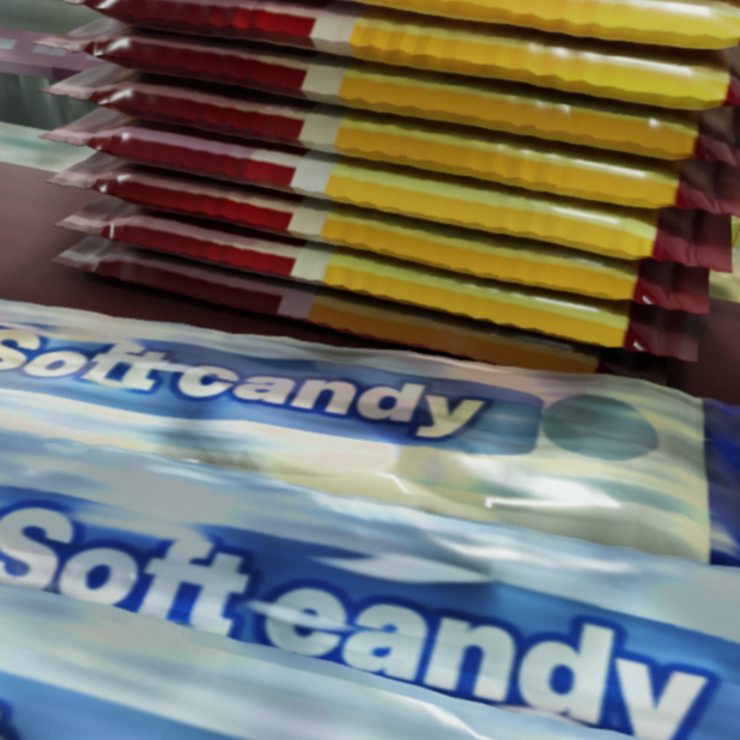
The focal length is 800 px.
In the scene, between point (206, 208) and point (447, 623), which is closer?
point (447, 623)

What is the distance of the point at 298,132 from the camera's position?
0.466 feet

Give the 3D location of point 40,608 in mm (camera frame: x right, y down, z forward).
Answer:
(-33, 24, 79)

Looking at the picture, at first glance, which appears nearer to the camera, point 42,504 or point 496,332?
point 42,504

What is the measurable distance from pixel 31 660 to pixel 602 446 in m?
0.078

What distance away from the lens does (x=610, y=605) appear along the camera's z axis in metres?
0.086

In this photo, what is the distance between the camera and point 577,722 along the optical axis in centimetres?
8.0

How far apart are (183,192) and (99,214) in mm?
26

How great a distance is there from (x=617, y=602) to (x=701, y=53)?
0.285ft

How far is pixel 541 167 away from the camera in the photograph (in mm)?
133

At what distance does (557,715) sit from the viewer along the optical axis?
0.080 m

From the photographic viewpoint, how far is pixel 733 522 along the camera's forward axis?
0.353ft

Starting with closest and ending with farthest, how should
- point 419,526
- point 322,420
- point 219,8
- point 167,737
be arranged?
1. point 167,737
2. point 419,526
3. point 322,420
4. point 219,8

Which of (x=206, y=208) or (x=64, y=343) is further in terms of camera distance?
(x=206, y=208)

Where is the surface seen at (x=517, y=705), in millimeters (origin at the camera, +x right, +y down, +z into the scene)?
(15, 34, 81)

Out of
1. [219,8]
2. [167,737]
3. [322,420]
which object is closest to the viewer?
[167,737]

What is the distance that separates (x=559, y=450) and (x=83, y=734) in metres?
0.070

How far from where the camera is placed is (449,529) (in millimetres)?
92

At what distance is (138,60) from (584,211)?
0.084 m

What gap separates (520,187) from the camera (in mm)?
141

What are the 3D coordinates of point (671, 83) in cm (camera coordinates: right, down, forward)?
(4.5, -4.3, 12.0)

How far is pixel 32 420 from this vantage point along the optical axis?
0.364 ft

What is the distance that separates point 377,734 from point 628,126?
9.8cm
